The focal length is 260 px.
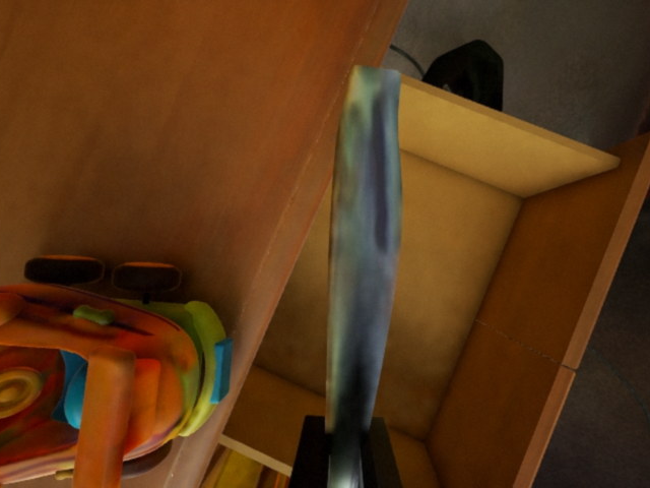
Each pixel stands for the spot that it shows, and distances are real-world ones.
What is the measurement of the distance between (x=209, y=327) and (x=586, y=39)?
4.467 ft

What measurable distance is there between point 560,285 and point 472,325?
0.378ft

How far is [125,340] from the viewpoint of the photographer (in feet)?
0.349

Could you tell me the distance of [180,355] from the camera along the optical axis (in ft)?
0.363

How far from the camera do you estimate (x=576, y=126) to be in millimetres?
803

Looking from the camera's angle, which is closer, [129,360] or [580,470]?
[129,360]

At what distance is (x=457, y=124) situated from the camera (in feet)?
0.713

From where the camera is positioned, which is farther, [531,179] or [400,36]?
[400,36]

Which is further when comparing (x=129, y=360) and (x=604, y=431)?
(x=604, y=431)

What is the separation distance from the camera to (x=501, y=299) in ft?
0.838

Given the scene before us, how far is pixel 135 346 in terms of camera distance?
0.348 feet

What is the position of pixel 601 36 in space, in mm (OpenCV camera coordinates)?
(927, -690, 807)

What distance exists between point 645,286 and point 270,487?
3.876 ft

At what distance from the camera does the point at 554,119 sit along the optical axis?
0.812m

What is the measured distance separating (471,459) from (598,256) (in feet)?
0.618

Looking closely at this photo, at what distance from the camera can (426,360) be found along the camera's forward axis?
0.290 m

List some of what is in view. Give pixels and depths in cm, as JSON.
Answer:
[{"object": "orange toy car", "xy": [16, 347], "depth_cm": 11.2}, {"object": "metal utensil", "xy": [365, 236], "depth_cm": 6.5}]

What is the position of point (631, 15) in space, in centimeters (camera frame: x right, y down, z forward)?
(102.4, -75.7, 79.9)
